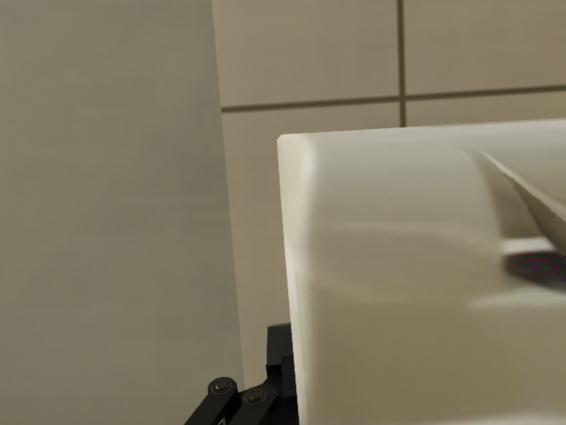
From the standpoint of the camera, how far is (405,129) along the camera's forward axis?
0.174 meters

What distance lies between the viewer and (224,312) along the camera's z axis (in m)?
0.443

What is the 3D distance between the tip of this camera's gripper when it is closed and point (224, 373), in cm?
29.3

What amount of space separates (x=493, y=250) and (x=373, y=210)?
26 mm

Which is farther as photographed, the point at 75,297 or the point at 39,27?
the point at 75,297

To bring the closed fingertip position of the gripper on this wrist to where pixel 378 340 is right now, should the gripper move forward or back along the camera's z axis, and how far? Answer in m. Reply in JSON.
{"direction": "back", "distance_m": 0.073}

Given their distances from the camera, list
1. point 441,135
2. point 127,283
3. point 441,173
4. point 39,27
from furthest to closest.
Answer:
point 127,283
point 39,27
point 441,135
point 441,173

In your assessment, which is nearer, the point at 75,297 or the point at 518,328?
the point at 518,328

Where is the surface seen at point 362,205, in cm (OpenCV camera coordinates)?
(1.7, -0.1, 12.5)

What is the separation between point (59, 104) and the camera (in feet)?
1.349

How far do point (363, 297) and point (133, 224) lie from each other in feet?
1.126

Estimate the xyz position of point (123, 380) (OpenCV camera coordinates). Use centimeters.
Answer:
(-12.5, 13.2, 45.3)

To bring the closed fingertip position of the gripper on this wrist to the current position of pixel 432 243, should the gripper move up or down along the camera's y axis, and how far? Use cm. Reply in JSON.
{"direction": "up", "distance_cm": 2.9}

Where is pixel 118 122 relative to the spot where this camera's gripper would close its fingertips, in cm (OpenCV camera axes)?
(-12.3, -10.0, 23.5)

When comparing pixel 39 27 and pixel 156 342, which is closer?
pixel 39 27

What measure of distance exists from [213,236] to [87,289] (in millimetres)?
105

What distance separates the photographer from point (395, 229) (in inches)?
4.69

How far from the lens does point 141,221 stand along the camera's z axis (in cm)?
42.9

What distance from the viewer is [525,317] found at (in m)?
0.104

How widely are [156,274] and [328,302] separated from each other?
0.344 m

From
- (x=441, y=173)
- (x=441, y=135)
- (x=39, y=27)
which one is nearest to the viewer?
(x=441, y=173)

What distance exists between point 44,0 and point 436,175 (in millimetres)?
357

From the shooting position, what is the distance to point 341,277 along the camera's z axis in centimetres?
11.3

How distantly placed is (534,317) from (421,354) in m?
0.022

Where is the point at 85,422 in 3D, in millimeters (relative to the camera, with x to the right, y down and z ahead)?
(-157, 167, 460)

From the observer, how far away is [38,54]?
40.4cm

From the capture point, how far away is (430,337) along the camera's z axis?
0.346 feet
